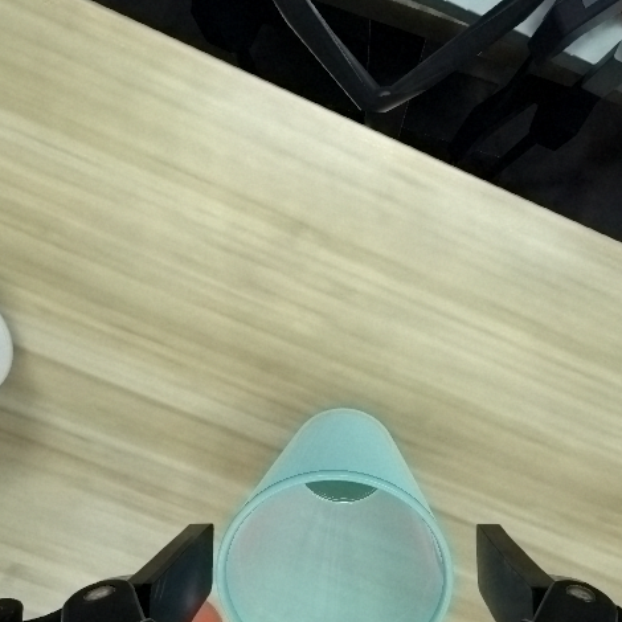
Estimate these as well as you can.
### Tell me how far the end effector's fingertips are from the light cyan cup near (364, 561). Spell it out.
four centimetres

### Test item: indicate whether the spot at (256, 467) is located left or right of the gripper.
left

### Aligning with the spot at (189, 282). Lateral correction? Vertical correction? Spell it out.
left: eight centimetres, up: eleven centimetres

### Still short of the spot at (256, 467) after the jaws advance 3 centimetres straight ahead? Yes or no?
yes

### distance from camera to the spot at (189, 282)? Spell it out.
eighteen centimetres

